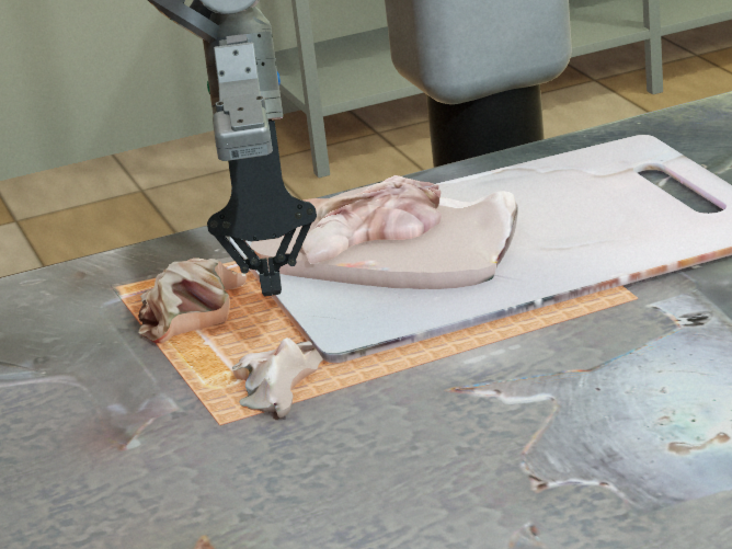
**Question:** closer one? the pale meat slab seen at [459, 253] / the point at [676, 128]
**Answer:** The pale meat slab seen at [459, 253]

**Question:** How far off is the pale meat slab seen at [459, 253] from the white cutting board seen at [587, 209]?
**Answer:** 0.17 m

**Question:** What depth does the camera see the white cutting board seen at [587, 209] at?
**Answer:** 1.77 m

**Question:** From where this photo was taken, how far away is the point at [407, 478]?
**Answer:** 1.40 m

